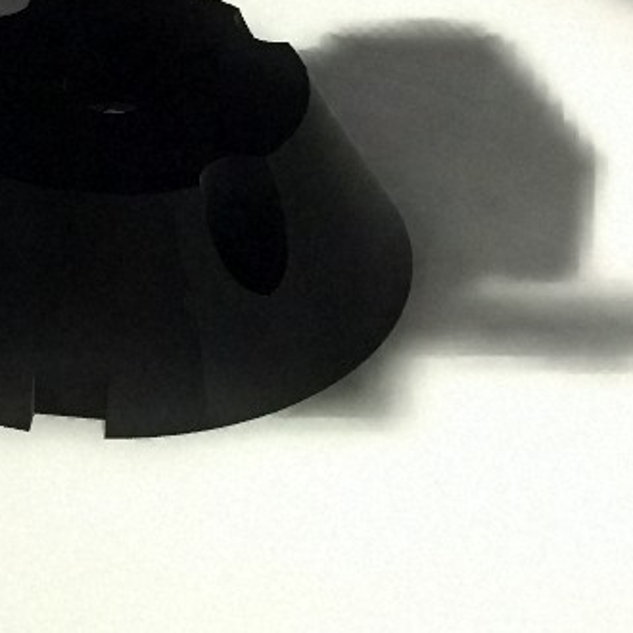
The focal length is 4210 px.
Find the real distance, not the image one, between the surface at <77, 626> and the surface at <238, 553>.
2.2 centimeters

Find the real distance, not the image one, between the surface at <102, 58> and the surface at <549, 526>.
8.1 centimeters

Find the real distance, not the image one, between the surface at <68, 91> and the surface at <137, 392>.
4.1 centimeters

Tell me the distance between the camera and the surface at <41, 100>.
49.4 centimeters

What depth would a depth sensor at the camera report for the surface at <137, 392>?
48.1 centimeters

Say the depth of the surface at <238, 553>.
46.6 centimeters

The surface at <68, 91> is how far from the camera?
50.1 centimeters

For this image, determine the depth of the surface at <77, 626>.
45.5 centimeters

